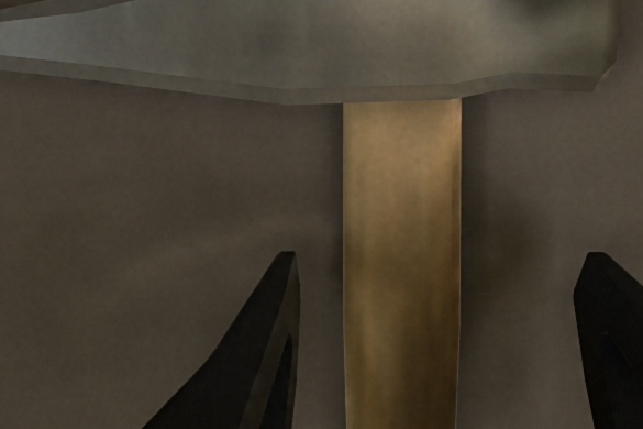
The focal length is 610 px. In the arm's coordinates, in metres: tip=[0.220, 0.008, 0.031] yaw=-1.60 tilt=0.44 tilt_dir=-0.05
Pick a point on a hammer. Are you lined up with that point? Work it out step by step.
Hammer: pixel (342, 33)
Where the gripper would land: (431, 244)
Gap right in the image ~ -0.018 m
Gap up in the image ~ 0.045 m
Image right, in the arm's axes = (cos(yaw), sin(yaw)) = (cos(-1.60), sin(-1.60)) = (-0.029, -1.000)
Image up, in the arm's axes = (-sin(yaw), cos(yaw)) = (1.000, -0.029)
Move = gap right * image right + gap up * image up = -0.018 * (-0.029, -1.000) + 0.045 * (1.000, -0.029) = (0.046, 0.017) m
Target = tip + move = (0.220, 0.008) + (0.046, 0.017) = (0.266, 0.025) m
Distance to move = sqrt(0.046**2 + 0.017**2) = 0.049 m
Lined up (within 0.02 m)? 0.049 >= 0.02, so no
